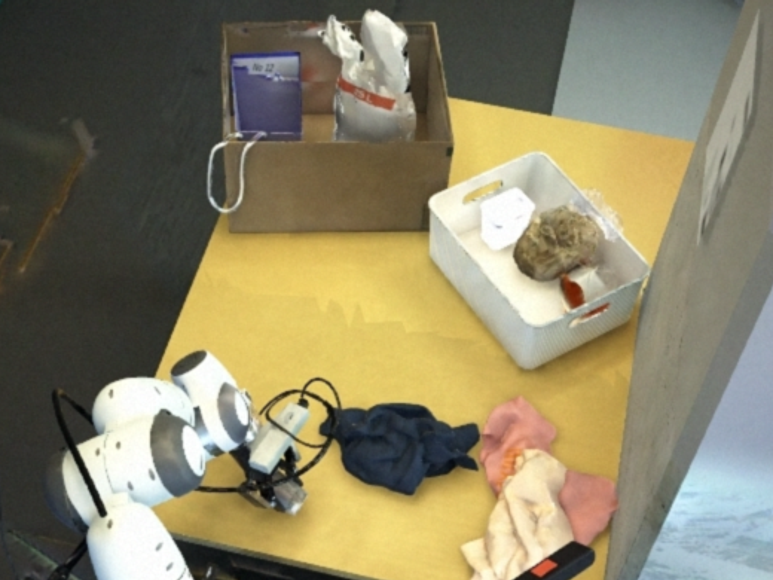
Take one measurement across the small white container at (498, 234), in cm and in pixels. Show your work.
Real span ≈ 12.1 cm
Edges: (481, 230), (533, 204)
Span in pixels = sqrt((533 - 481)^2 + (230 - 204)^2) = 58 px
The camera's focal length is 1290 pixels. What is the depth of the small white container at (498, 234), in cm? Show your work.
Depth = focal length * real span / span in pixels = 1290 * 12.1 / 58 = 269.1 cm
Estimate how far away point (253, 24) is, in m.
2.745
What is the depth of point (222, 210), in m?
2.661
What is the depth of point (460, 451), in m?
2.383
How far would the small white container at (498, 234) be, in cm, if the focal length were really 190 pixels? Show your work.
Depth = focal length * real span / span in pixels = 190 * 12.1 / 58 = 39.6 cm
